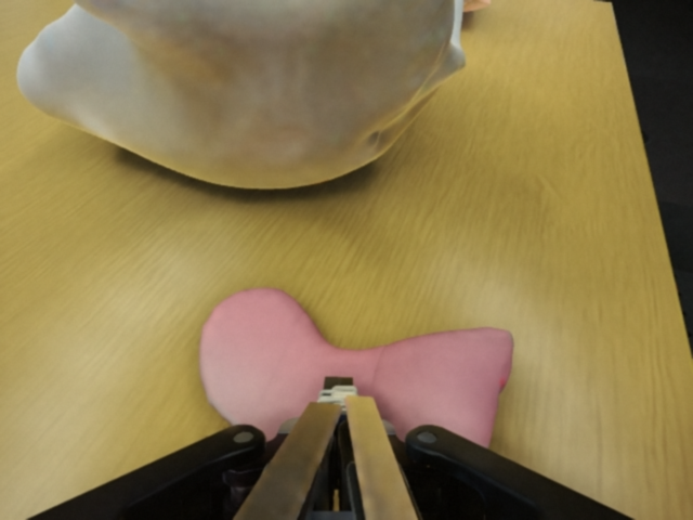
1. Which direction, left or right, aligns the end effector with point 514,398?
right
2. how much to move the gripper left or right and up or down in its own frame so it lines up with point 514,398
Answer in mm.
right by 87 millimetres, then down by 14 millimetres
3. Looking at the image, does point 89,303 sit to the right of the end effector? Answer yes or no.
no
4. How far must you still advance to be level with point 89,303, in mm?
69 millimetres
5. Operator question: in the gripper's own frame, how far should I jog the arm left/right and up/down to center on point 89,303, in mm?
left by 148 millimetres, then up by 27 millimetres
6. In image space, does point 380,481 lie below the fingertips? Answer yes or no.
yes
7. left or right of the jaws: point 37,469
left
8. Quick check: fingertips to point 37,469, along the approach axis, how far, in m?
0.010 metres
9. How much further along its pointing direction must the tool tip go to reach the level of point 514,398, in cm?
3.5 centimetres
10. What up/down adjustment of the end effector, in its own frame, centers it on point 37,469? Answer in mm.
down by 35 millimetres
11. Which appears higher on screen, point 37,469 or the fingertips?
the fingertips
